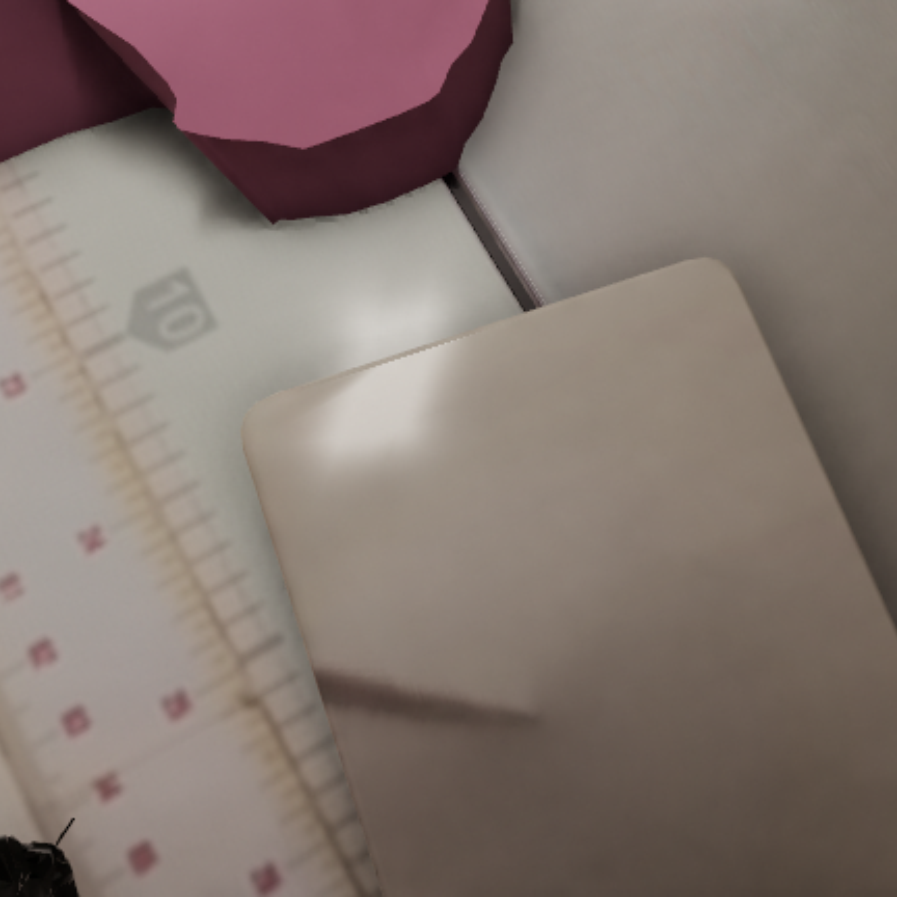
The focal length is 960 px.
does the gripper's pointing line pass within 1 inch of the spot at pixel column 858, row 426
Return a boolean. False
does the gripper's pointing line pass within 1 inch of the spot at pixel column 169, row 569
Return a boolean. False
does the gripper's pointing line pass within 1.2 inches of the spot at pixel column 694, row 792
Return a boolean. True
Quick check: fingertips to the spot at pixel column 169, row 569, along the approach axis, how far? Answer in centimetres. About 4.2 centimetres.
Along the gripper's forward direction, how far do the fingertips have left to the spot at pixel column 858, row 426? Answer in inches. About 2.6 inches.
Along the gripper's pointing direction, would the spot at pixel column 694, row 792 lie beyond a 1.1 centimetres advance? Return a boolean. True
